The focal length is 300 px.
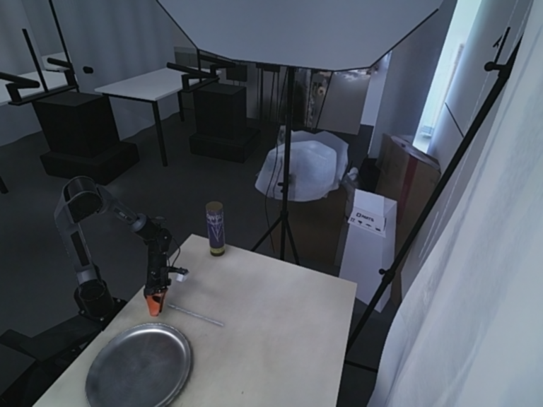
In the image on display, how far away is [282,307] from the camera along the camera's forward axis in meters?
1.002

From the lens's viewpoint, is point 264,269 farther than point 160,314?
Yes

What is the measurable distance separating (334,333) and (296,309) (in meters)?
0.138

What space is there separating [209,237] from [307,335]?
48.6 cm

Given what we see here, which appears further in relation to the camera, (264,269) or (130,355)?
(264,269)

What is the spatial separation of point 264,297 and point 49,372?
708 millimetres

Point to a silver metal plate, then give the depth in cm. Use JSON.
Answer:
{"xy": [133, 365], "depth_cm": 82.4}

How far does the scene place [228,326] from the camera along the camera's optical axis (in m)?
0.936

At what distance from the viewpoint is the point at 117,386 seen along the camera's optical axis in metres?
0.778

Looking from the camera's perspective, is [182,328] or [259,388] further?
[182,328]

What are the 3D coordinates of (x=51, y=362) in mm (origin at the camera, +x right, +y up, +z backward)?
(-674, -490, -932)

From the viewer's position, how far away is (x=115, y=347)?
86.0 cm

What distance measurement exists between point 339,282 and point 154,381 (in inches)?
25.88

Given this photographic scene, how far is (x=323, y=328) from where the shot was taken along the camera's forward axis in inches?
37.09

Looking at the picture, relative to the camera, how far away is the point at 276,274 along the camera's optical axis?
43.97 inches

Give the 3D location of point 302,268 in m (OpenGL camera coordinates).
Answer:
(0.119, -0.247, -1.146)

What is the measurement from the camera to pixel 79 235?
0.772 meters

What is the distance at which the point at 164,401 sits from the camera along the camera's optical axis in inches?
29.63
